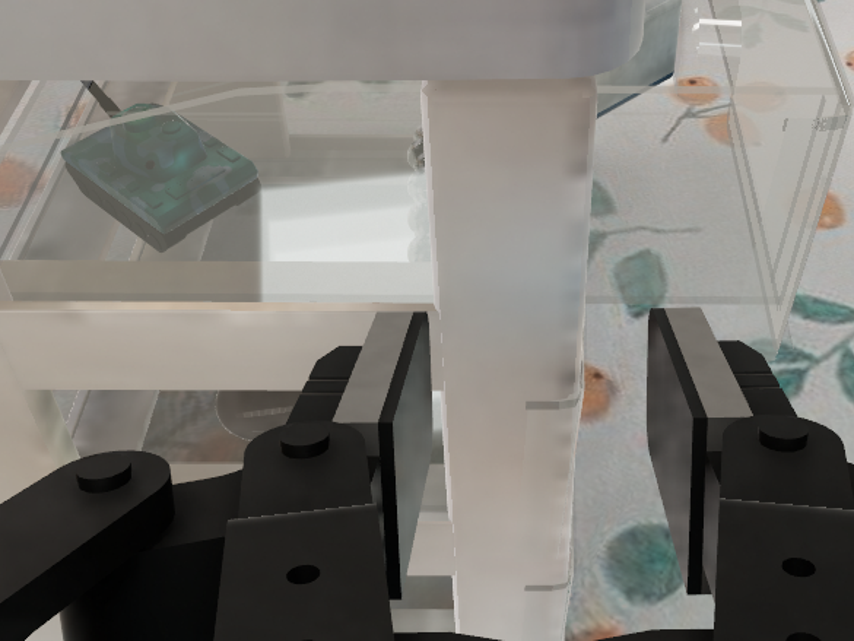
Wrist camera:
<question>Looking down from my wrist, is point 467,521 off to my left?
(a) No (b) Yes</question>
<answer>b</answer>
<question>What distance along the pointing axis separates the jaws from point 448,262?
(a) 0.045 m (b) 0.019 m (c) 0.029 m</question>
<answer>c</answer>
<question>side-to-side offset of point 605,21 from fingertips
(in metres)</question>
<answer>Right: 0.009 m.</answer>
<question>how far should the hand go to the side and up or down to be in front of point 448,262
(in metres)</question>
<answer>Left: 0.014 m / up: 0.009 m.</answer>
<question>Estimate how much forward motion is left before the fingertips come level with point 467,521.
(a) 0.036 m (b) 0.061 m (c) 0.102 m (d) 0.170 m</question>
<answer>b</answer>
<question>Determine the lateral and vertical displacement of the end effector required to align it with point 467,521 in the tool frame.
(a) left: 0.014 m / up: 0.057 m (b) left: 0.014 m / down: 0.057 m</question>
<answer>b</answer>
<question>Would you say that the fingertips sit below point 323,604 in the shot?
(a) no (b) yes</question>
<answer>a</answer>
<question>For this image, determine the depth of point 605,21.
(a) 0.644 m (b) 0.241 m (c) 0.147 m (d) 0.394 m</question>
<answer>c</answer>
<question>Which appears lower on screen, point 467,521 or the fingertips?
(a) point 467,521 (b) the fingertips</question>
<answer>a</answer>
